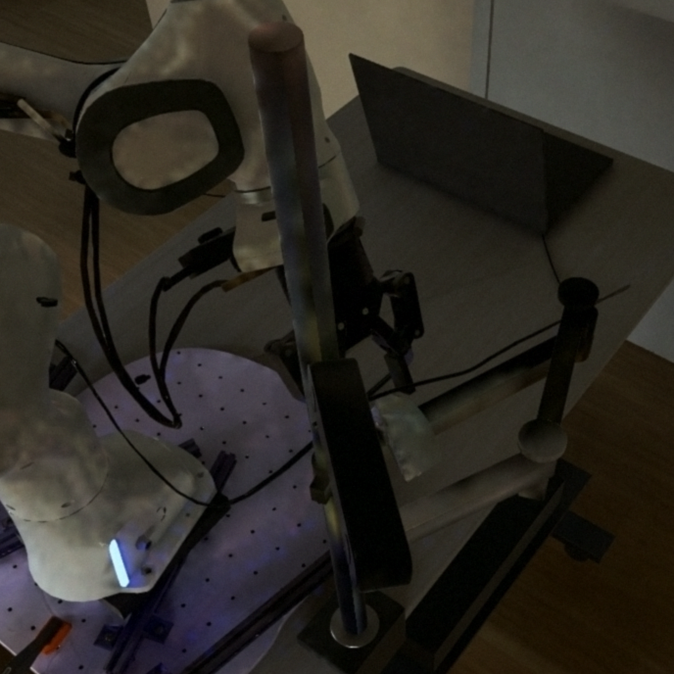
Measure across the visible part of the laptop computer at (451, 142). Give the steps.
True size ~ 37.5 cm
Edge pixels: (362, 105), (581, 198)
Size in pixels = sqrt((581 - 362)**2 + (198 - 105)**2) = 238 px
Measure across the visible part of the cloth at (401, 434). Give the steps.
True size ~ 3.9 cm
Edge pixels: (386, 443), (427, 421)
Size in pixels = sqrt((427 - 386)**2 + (443 - 421)**2) = 47 px
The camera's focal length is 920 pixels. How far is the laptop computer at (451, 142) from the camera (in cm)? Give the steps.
Depth = focal length * true size / size in pixels = 920 * 37.5 / 238 = 145.0 cm
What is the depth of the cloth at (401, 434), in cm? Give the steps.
Depth = focal length * true size / size in pixels = 920 * 3.9 / 47 = 76.3 cm
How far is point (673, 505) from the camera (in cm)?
238.4
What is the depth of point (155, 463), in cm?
101.0
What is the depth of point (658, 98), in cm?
214.5
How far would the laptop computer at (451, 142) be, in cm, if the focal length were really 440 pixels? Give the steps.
Depth = focal length * true size / size in pixels = 440 * 37.5 / 238 = 69.3 cm
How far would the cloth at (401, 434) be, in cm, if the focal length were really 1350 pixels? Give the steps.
Depth = focal length * true size / size in pixels = 1350 * 3.9 / 47 = 112.0 cm
